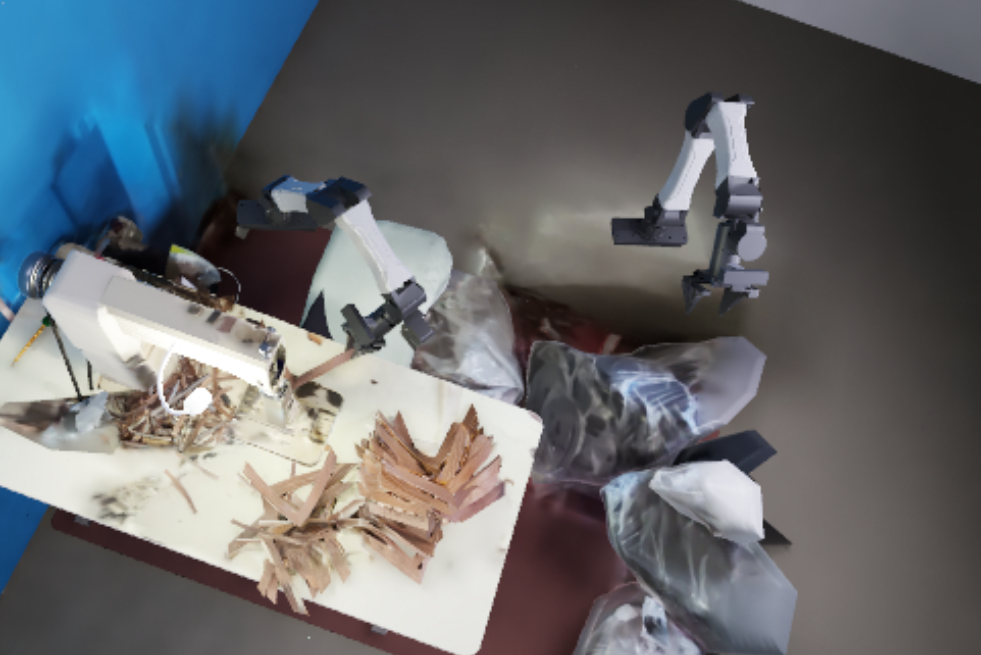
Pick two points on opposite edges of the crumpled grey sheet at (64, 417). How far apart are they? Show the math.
Physical size ≈ 11.9 cm
Endpoints: (63, 398), (67, 450)
Apparent size = √((67 − 63)² + (450 − 398)²) = 52 px
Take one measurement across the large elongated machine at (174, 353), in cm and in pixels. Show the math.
Physical size ≈ 65.3 cm
Endpoints: (42, 301), (336, 417)
Apparent size = √((336 − 42)² + (417 − 301)²) = 316 px
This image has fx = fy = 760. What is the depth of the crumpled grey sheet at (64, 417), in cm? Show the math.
Depth = focal length × physical size ÷ apparent size = 760 × 11.9 ÷ 52 = 173.9 cm
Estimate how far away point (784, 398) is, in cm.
270.2
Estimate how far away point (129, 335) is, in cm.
139.6
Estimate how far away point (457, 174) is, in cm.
289.3
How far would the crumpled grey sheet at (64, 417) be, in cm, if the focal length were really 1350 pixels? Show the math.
Depth = focal length × physical size ÷ apparent size = 1350 × 11.9 ÷ 52 = 308.9 cm
